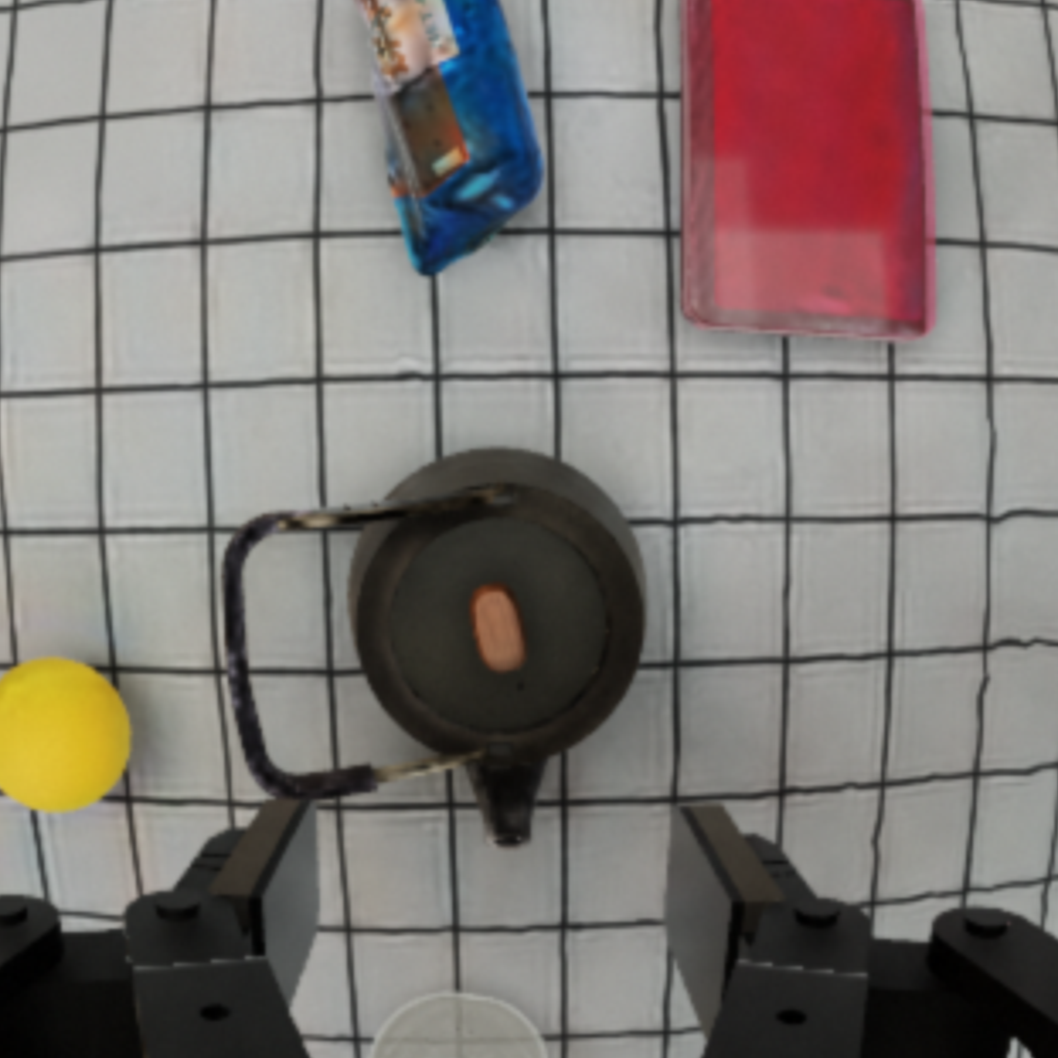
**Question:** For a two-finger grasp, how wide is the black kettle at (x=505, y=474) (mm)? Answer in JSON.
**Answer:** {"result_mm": 114}

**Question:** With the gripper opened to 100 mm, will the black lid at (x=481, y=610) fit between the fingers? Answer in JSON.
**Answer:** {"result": true}

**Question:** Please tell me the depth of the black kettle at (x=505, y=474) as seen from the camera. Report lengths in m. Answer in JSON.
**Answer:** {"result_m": 0.292}

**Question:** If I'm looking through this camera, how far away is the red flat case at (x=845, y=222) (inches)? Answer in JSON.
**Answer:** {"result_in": 12.4}

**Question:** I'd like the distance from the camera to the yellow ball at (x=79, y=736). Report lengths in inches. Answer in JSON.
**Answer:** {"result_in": 11.9}

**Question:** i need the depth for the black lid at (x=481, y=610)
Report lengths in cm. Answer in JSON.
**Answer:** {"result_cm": 27.8}

